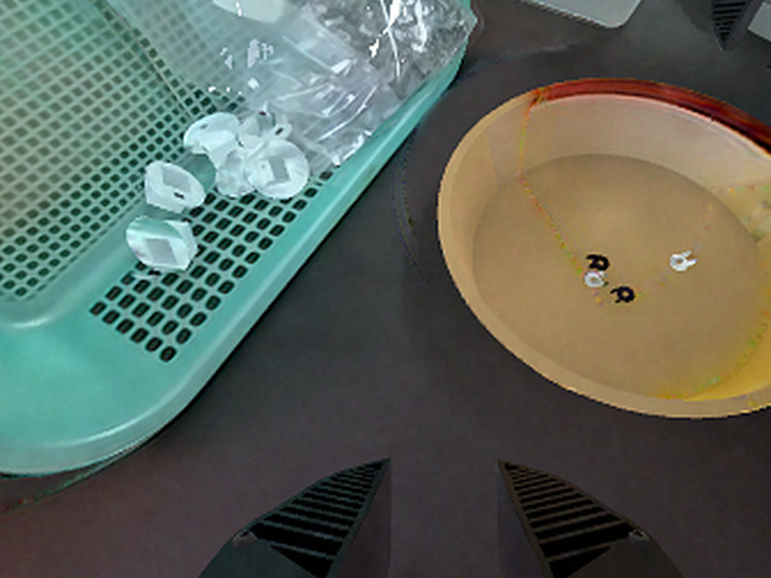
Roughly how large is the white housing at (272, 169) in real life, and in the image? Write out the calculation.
Physical size ≈ 3.7 cm
Endpoints: (246, 169), (309, 169)
Size in the image = 309 - 246 = 63 px
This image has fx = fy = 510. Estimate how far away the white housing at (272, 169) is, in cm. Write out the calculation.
Distance = focal length · physical size / size in the image = 510 · 3.7 / 63 = 30.0 cm
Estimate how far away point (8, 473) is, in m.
0.196
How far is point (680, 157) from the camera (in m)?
0.328
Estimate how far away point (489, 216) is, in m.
0.317
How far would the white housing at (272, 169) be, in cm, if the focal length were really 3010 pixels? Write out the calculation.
Distance = focal length · physical size / size in the image = 3010 · 3.7 / 63 = 176.8 cm
